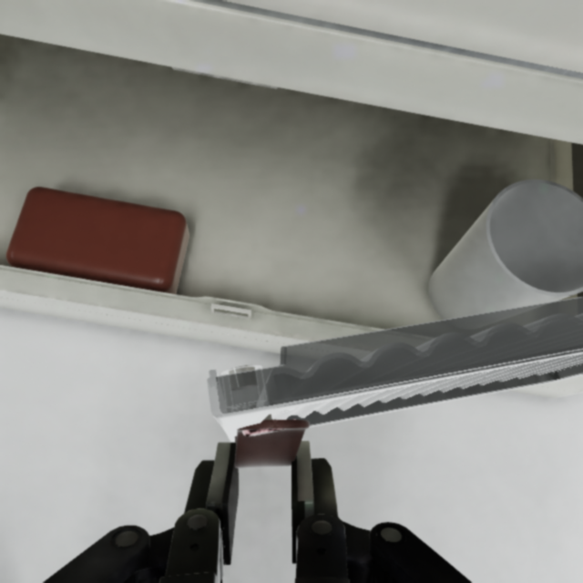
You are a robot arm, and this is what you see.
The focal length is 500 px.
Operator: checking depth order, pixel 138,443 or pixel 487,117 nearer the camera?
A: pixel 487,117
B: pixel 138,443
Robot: A
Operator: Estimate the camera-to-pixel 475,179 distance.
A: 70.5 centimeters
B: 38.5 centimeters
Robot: B
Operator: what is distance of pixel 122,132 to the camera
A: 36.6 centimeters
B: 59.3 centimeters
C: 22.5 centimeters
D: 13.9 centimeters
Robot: A
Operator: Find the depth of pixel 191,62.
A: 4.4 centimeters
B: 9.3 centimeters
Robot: B
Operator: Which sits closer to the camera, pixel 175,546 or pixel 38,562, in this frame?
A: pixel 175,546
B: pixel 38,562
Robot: A
